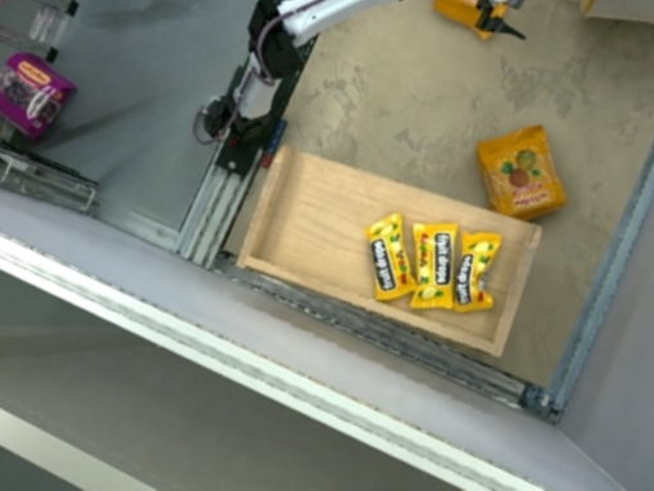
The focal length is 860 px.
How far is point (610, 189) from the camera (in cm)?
165.2
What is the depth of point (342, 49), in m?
1.764
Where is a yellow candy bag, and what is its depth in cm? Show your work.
Pixel: (430, 276)
Edges: (433, 306), (435, 225)
Size in the image = √((435 - 433)² + (306 - 225)²) = 81 px
Physical size ≈ 11.9 cm
Depth = focal length · physical size / size in the image = 860 · 11.9 / 81 = 126.3 cm
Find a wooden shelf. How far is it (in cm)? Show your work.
Pixel: (312, 223)
Edges: (258, 204), (521, 292)
Size in the image = √((521 - 258)² + (292 - 204)²) = 277 px
Physical size ≈ 39.6 cm
Depth = focal length · physical size / size in the image = 860 · 39.6 / 277 = 122.9 cm
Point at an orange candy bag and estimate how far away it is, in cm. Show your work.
Pixel: (508, 165)
Edges: (506, 134), (532, 217)
Size in the image = √((532 - 506)² + (217 - 134)²) = 87 px
Physical size ≈ 17.0 cm
Depth = focal length · physical size / size in the image = 860 · 17.0 / 87 = 168.0 cm
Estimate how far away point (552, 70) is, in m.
1.694
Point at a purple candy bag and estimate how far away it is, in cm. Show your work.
Pixel: (21, 105)
Edges: (0, 73), (55, 114)
Size in the image = √((55 - 0)² + (114 - 73)²) = 69 px
Physical size ≈ 13.9 cm
Depth = focal length · physical size / size in the image = 860 · 13.9 / 69 = 173.2 cm
